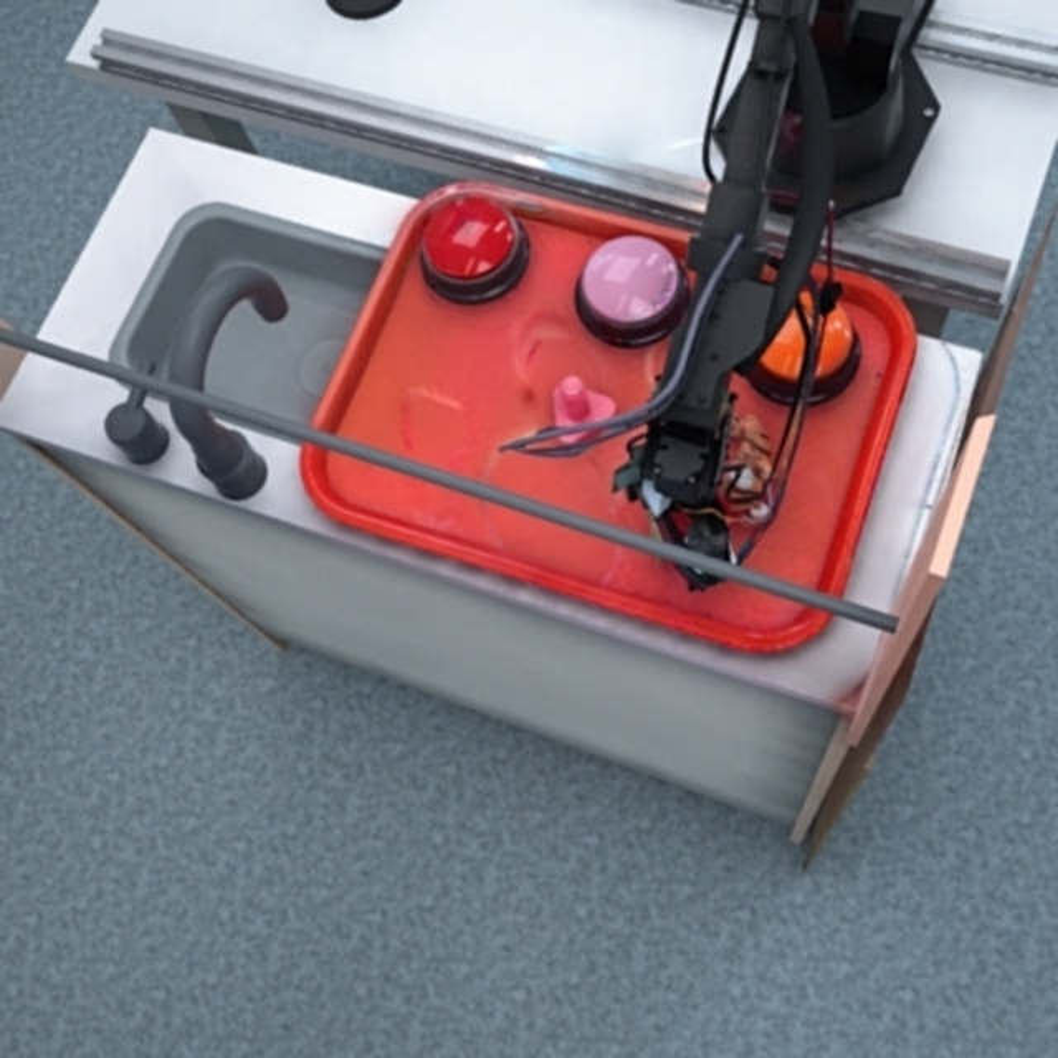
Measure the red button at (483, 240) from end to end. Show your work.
Actual span ≈ 8.5 cm
Endpoints: (434, 290), (511, 213)
Span in the image = √((511 - 434)² + (290 - 213)²) = 109 px
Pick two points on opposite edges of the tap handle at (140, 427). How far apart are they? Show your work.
Actual span ≈ 5.1 cm
Endpoints: (119, 405), (164, 454)
Span in the image = √((164 - 119)² + (454 - 405)²) = 67 px
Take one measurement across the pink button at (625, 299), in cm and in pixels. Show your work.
Actual span ≈ 8.4 cm
Endpoints: (591, 334), (672, 253)
Span in the image = √((672 - 591)² + (334 - 253)²) = 115 px
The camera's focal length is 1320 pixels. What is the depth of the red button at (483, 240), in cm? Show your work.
Depth = focal length × actual span / span in the image = 1320 × 8.5 / 109 = 102.9 cm
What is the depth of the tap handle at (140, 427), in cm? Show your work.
Depth = focal length × actual span / span in the image = 1320 × 5.1 / 67 = 100.5 cm
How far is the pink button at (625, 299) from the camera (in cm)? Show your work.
Depth = focal length × actual span / span in the image = 1320 × 8.4 / 115 = 96.4 cm
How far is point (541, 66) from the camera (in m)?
1.098
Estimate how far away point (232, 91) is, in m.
1.105
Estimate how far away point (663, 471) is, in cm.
73.8
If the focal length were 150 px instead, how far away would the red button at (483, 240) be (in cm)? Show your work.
Depth = focal length × actual span / span in the image = 150 × 8.5 / 109 = 11.7 cm
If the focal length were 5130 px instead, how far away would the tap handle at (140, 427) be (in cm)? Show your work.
Depth = focal length × actual span / span in the image = 5130 × 5.1 / 67 = 390.5 cm
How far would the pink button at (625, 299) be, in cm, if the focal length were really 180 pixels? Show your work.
Depth = focal length × actual span / span in the image = 180 × 8.4 / 115 = 13.1 cm
